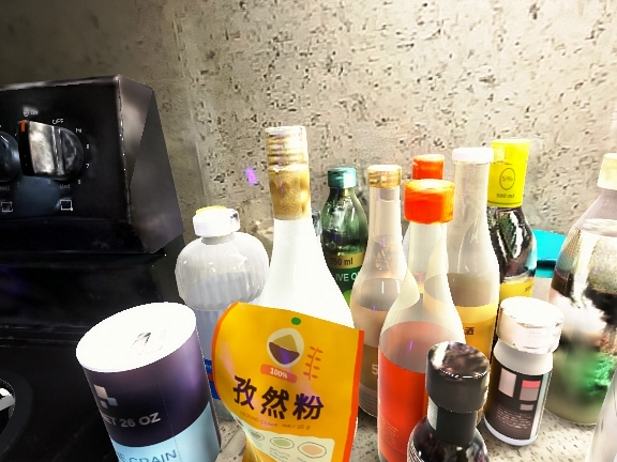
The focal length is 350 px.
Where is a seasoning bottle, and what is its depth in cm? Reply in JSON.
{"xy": [529, 360], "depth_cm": 28.2}
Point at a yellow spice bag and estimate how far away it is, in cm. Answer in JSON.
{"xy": [306, 382], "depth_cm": 25.6}
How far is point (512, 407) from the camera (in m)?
0.30
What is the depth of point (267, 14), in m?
0.39
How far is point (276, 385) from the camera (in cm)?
26.4
